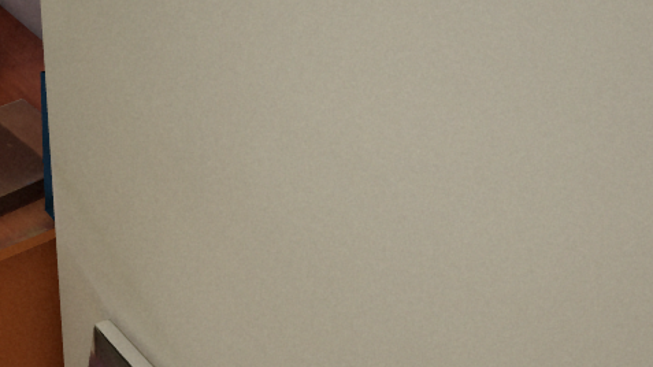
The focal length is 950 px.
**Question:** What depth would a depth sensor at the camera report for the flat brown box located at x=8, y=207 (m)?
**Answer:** 1.61

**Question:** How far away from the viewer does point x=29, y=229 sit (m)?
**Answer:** 1.59

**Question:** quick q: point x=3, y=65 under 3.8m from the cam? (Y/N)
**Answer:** Y

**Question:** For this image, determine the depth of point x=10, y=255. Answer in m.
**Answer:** 1.57

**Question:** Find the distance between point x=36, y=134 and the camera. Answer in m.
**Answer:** 1.73

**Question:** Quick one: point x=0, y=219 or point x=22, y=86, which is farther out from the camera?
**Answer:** point x=22, y=86

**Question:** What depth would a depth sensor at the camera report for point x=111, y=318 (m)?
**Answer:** 1.54

